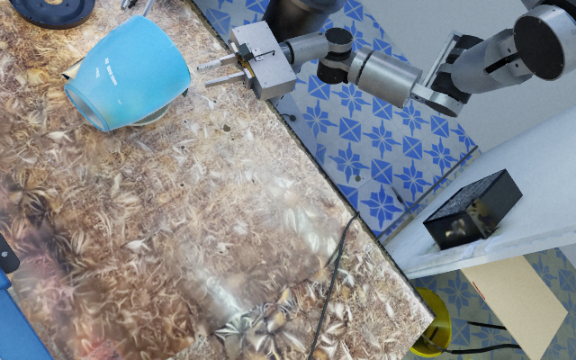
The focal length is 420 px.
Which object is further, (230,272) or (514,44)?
(230,272)

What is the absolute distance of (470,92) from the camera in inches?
28.96

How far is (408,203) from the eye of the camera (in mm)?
2231

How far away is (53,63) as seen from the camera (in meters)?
0.795

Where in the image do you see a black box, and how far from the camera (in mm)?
(472,221), 1252 mm

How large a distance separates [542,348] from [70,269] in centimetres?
138.0

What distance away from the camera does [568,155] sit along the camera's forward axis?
1.429 metres

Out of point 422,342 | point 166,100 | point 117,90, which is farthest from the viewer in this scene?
point 422,342

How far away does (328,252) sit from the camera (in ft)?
2.827

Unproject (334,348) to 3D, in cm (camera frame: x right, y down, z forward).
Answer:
(8.8, 32.2, 79.6)

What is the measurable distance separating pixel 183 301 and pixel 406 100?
0.585 m

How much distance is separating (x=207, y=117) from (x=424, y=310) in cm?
61.6

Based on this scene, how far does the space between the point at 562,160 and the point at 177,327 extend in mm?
1361

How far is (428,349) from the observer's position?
1.759 metres

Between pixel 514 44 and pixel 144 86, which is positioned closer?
pixel 514 44

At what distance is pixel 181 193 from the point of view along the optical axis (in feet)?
2.608

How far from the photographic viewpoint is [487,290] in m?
1.325

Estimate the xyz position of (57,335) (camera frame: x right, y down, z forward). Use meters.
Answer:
(-0.358, 0.241, 0.648)
